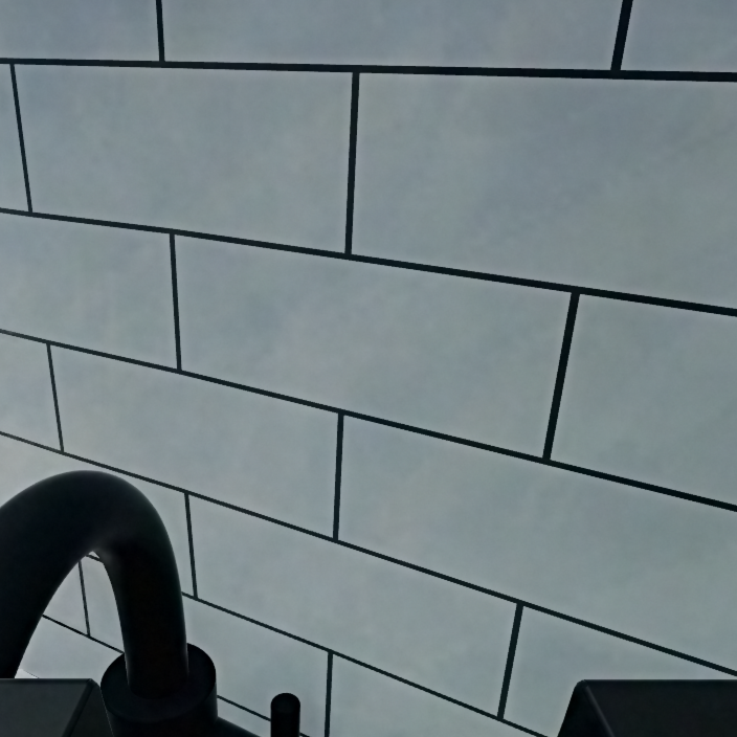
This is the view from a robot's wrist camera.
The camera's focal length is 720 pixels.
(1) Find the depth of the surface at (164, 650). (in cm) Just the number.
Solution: 18
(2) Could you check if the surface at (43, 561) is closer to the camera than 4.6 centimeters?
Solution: No.
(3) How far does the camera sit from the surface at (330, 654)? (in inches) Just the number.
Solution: 8
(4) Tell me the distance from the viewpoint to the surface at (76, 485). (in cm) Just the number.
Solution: 13
